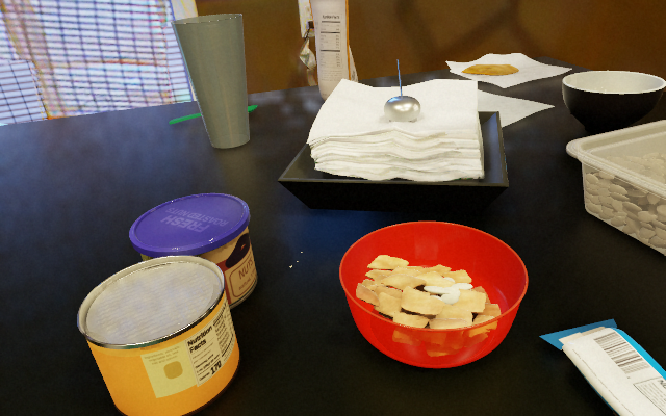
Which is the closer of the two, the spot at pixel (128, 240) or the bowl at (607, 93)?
the spot at pixel (128, 240)
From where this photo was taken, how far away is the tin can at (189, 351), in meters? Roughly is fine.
~0.26 m
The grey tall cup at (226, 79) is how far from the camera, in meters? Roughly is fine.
~0.63 m
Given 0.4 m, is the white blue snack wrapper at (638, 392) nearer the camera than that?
yes
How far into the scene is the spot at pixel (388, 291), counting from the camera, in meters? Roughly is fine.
~0.30 m
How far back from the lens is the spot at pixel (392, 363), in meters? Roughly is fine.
~0.30 m
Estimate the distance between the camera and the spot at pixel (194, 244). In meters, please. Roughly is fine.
~0.32 m
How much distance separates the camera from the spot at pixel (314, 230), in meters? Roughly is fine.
~0.46 m
